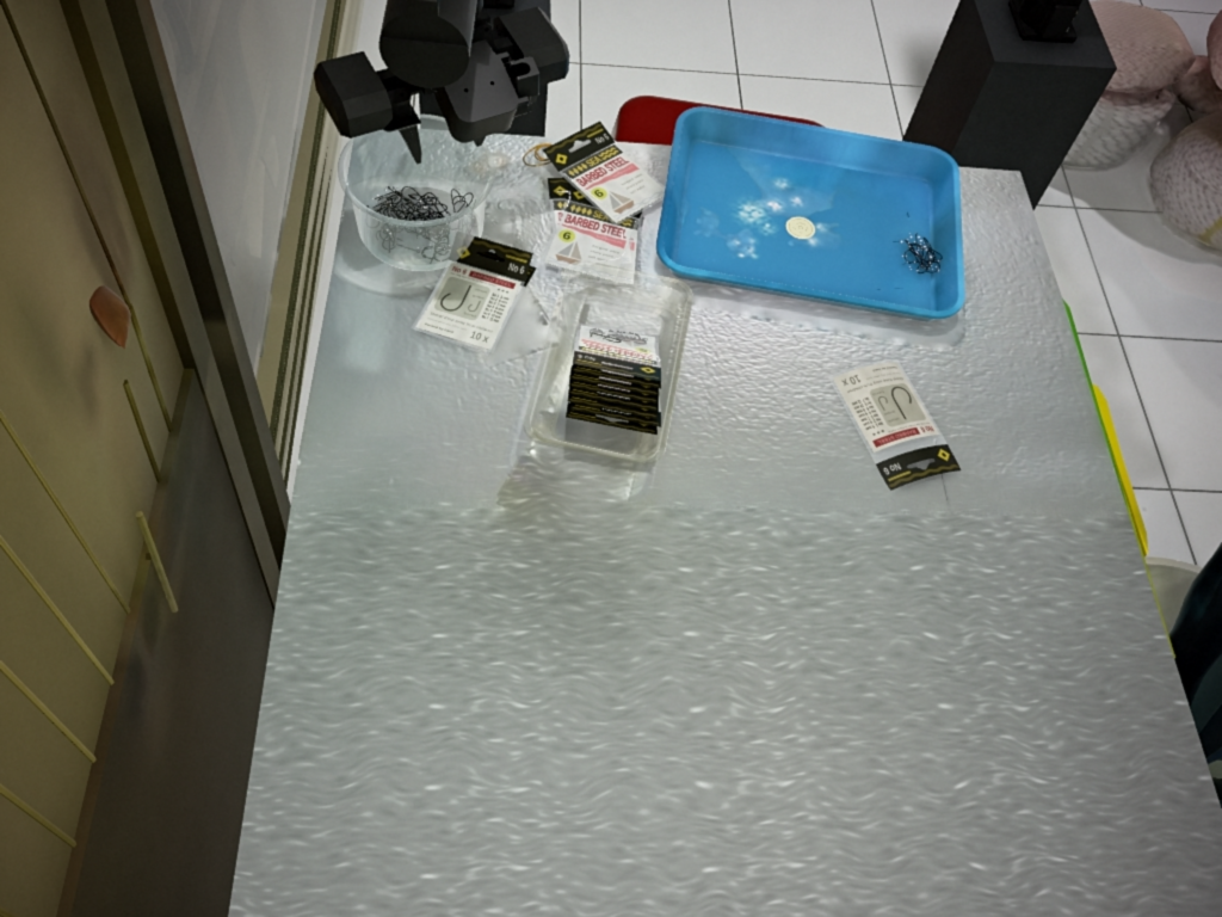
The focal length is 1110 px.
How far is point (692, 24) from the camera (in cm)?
236.8
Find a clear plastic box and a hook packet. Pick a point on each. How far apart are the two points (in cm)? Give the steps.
Clear plastic box: at (542, 417), depth ≈ 88.3 cm
Hook packet: at (450, 313), depth ≈ 94.0 cm
Offset in the image plane ≈ 12.1 cm
Depth offset = 94.0 − 88.3 = 5.7 cm
Distance = √(offset in the image plane² + depth offset²) = √(12.1² + 5.7²) = 13.4 cm
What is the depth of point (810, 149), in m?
1.08
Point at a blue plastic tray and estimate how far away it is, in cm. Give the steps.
Position in the image: (800, 214)
Edge pixels: (664, 187), (963, 240)
Apparent size = √((963 − 664)² + (240 − 187)²) = 304 px
Real size ≈ 27.6 cm
Depth = focal length × real size ÷ apparent size = 1110 × 27.6 ÷ 304 = 100.8 cm
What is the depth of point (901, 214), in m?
1.06
